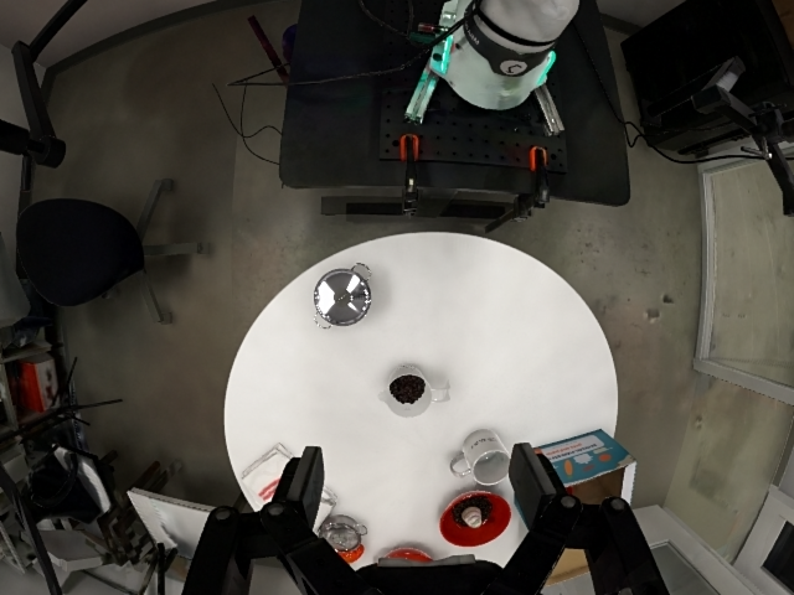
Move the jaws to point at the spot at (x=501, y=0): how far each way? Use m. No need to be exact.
Adjust 0.09 m to the right and 0.33 m up.
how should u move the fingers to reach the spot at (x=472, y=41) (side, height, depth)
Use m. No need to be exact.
I'd say 0.08 m to the right, 0.33 m up and 0.28 m forward.
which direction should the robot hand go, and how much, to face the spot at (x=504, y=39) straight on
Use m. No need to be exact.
0.11 m to the right and 0.31 m up should do it.
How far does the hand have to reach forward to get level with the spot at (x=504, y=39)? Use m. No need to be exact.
0.24 m ahead.
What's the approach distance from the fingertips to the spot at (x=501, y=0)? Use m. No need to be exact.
About 0.18 m.
